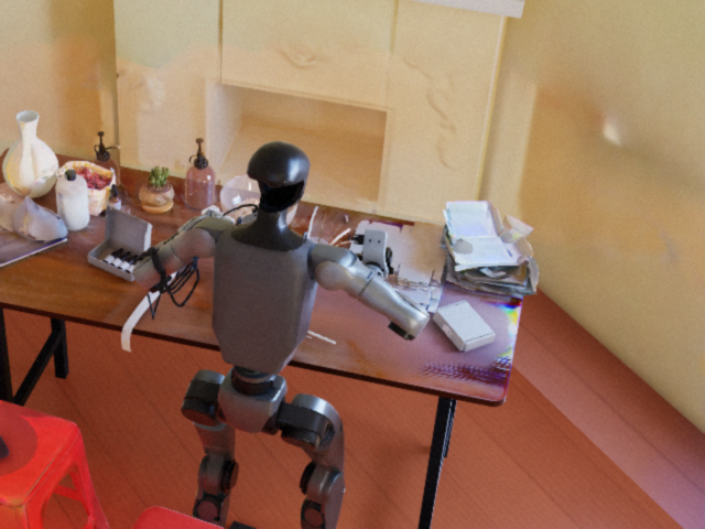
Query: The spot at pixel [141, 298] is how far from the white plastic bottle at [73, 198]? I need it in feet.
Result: 1.0
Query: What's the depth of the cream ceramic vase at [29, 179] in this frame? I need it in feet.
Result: 11.2
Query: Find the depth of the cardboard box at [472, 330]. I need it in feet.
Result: 10.4
